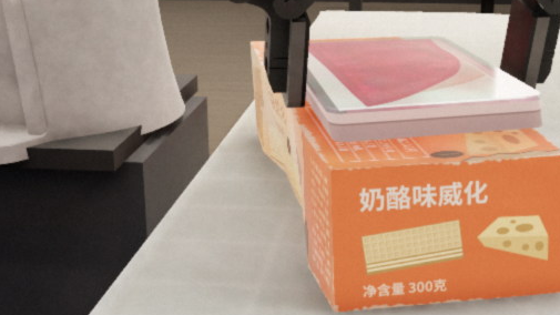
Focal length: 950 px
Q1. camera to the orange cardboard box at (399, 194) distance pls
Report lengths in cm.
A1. I'd estimate 31.3 centimetres.

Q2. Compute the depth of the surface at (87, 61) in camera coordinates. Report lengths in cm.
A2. The surface at (87, 61) sits about 50.1 centimetres away.

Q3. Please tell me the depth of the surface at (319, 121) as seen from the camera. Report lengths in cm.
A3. Somewhere near 36.2 centimetres.

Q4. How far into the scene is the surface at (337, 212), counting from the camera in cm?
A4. It's 31.2 centimetres away.

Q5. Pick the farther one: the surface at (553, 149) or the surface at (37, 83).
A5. Looks like the surface at (37, 83).

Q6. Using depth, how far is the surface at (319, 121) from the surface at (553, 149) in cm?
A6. Estimated: 8.9 centimetres.

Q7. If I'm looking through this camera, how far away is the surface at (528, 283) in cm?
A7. That's 33.1 centimetres.

